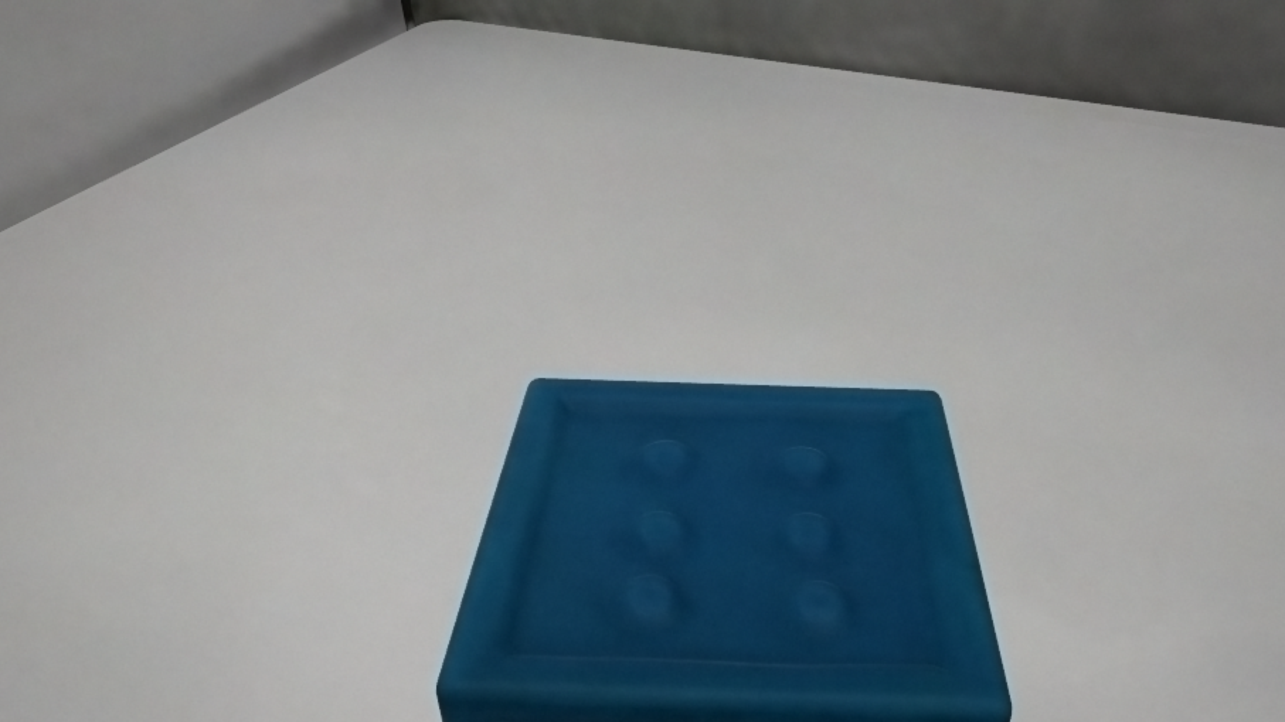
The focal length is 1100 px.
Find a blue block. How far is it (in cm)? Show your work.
Position in the image: (813, 688)
Opposite edges: (449, 642), (997, 642)
Apparent span = 997 - 449 = 548 px
Real span ≈ 5.3 cm
Distance = focal length * real span / apparent span = 1100 * 5.3 / 548 = 10.6 cm
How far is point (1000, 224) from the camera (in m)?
0.671
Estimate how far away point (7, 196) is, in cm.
65.4
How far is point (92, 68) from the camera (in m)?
0.689
